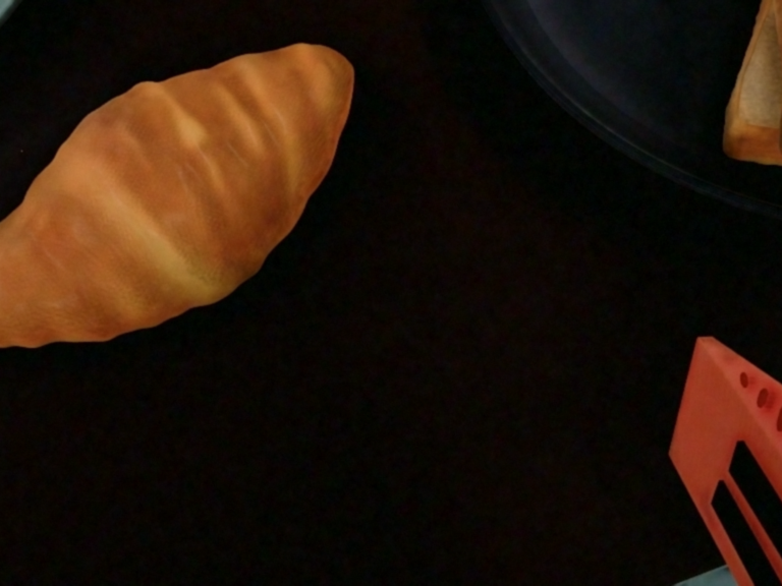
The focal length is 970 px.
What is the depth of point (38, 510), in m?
0.29
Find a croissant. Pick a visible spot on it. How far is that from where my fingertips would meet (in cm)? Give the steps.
Where the fingertips would meet: pixel (319, 339), depth ≈ 18.4 cm
Croissant: pixel (79, 246), depth ≈ 28.5 cm
Ahead = object depth − fingertip depth = 28.5 − 18.4 = 10.1 cm
Right of the fingertips ≈ -6.9 cm
Down from the fingertips ≈ -2.2 cm
Straight-line distance = √(ahead² + right² + down²) = √(10.1² + (-6.9)² + (-2.2)²) = 12.4 cm
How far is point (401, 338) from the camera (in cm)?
29.8
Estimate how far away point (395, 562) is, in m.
0.27
